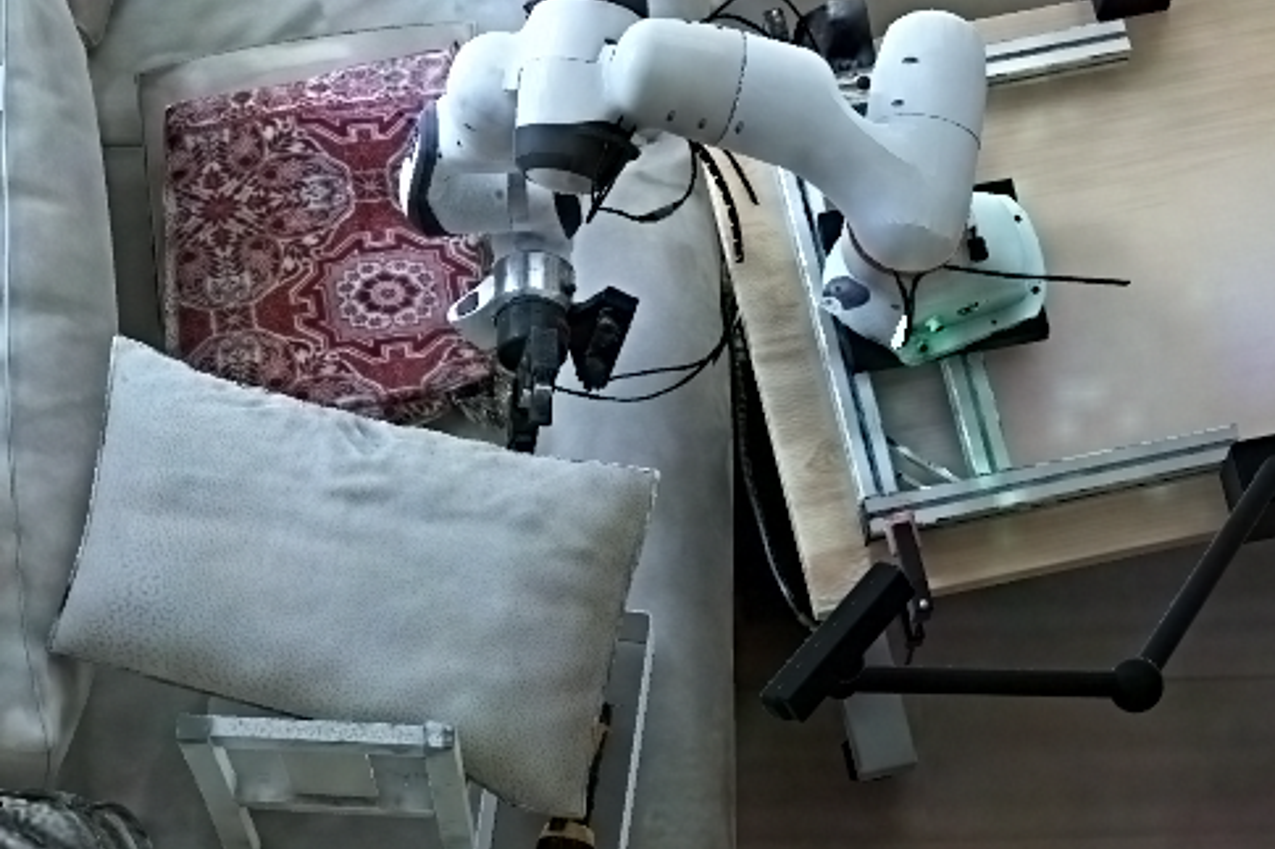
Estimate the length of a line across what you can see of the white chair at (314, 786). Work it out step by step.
Actual size ≈ 27.0 cm
Endpoints: (195, 778), (467, 798)
Size in the image = √((467 - 195)² + (798 - 778)²) = 273 px
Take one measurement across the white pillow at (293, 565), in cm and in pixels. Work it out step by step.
Actual size ≈ 54.4 cm
Endpoints: (89, 514), (617, 647)
Size in the image = √((617 - 89)² + (647 - 514)²) = 544 px
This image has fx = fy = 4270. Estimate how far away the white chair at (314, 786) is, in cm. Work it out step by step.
Distance = focal length · actual size / size in the image = 4270 · 27.0 / 273 = 422.3 cm
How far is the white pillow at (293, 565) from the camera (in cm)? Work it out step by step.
Distance = focal length · actual size / size in the image = 4270 · 54.4 / 544 = 427.0 cm
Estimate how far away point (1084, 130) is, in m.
4.465
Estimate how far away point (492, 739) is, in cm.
423.9
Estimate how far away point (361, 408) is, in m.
4.600
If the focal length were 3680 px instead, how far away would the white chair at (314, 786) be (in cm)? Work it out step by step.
Distance = focal length · actual size / size in the image = 3680 · 27.0 / 273 = 364.0 cm
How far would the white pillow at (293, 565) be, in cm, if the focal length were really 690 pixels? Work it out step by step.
Distance = focal length · actual size / size in the image = 690 · 54.4 / 544 = 69.0 cm
